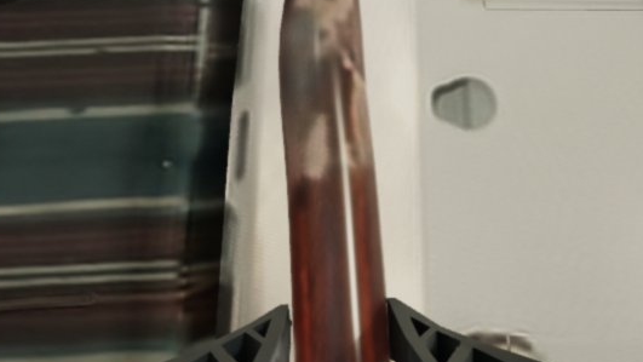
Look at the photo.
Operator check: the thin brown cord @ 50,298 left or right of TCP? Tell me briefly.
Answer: Left, no doubt.
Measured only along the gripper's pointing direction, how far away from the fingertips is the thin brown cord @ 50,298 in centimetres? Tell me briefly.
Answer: 7 cm forward.
